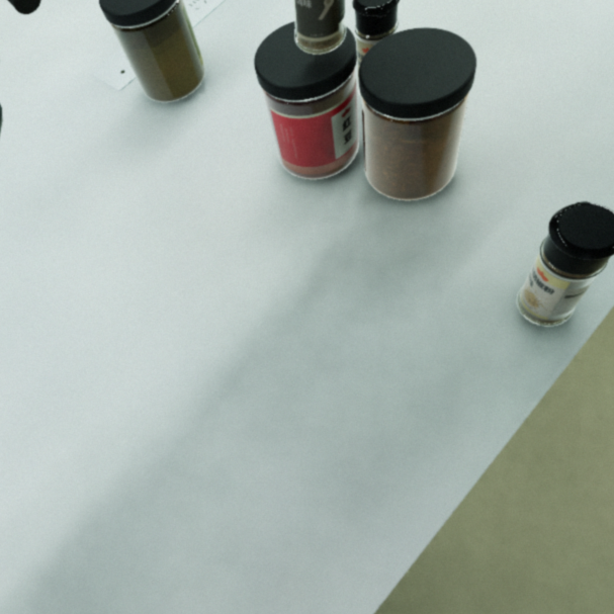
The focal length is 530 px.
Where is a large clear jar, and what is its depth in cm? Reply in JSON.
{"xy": [151, 46], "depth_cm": 56.6}
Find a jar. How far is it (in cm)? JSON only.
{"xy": [318, 127], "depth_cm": 46.4}
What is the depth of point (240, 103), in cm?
60.9
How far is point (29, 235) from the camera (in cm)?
59.1
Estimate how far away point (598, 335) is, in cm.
111.8
